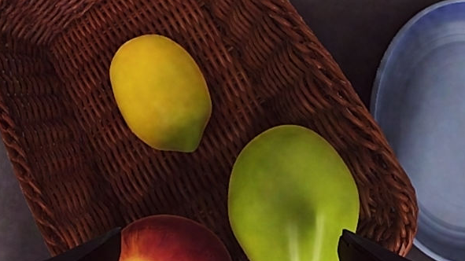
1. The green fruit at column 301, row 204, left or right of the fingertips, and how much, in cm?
Around 2.9 cm right.
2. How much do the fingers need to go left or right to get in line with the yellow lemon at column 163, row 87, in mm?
From here, 36 mm left.
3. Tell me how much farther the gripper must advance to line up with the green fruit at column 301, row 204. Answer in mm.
17 mm.
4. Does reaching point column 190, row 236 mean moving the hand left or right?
Left for point column 190, row 236.
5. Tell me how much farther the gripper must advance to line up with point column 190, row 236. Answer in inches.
Around 1.3 in forward.
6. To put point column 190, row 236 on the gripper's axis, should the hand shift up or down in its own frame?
Move the gripper down.
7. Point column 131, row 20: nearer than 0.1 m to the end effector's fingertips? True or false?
false
